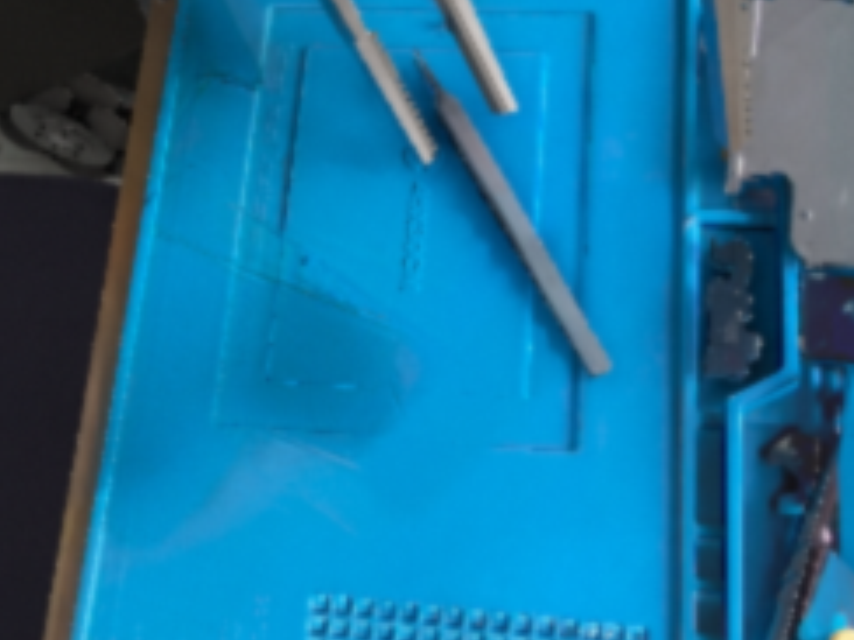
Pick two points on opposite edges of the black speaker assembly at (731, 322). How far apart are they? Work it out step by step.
True size: about 5.5 cm
Edge pixels: (731, 237), (731, 381)
Apparent size = 381 - 237 = 144 px
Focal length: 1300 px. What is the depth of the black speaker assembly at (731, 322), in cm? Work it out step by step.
Distance from the camera = focal length * true size / apparent size = 1300 * 5.5 / 144 = 49.7 cm
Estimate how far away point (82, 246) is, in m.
0.86
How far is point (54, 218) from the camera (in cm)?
87.4
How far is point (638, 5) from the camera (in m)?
0.54
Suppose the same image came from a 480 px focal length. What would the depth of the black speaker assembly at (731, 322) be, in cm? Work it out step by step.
Distance from the camera = focal length * true size / apparent size = 480 * 5.5 / 144 = 18.3 cm
